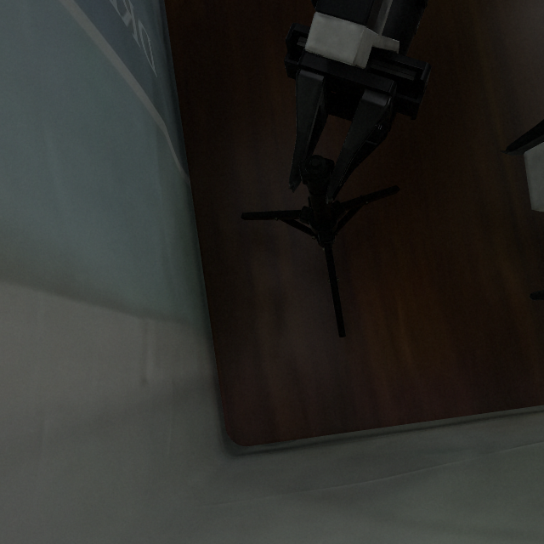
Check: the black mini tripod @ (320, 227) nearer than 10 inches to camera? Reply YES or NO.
NO

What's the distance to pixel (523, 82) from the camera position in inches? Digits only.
24.0

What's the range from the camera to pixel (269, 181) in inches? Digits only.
24.4

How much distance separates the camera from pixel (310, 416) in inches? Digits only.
22.4

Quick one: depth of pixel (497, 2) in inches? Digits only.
24.8

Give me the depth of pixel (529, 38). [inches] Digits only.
24.3

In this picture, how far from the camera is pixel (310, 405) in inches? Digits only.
22.5

